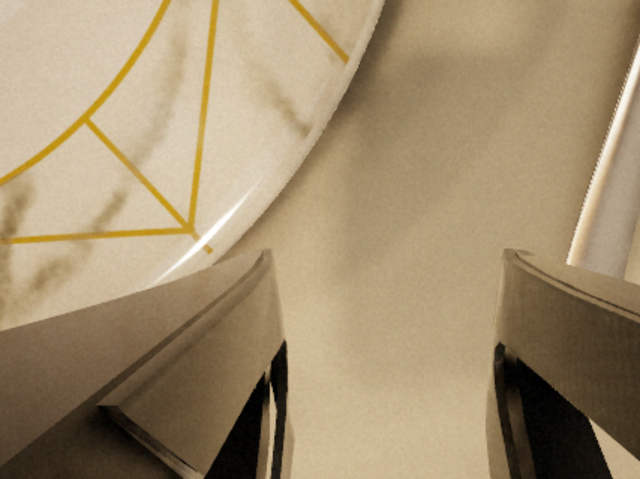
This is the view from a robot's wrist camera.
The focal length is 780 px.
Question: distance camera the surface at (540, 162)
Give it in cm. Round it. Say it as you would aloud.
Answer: eighteen centimetres

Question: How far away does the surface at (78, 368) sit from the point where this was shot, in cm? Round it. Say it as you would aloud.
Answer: four centimetres

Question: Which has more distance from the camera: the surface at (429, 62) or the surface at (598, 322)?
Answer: the surface at (429, 62)

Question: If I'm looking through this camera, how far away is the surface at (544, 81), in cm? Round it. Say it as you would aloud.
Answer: seventeen centimetres

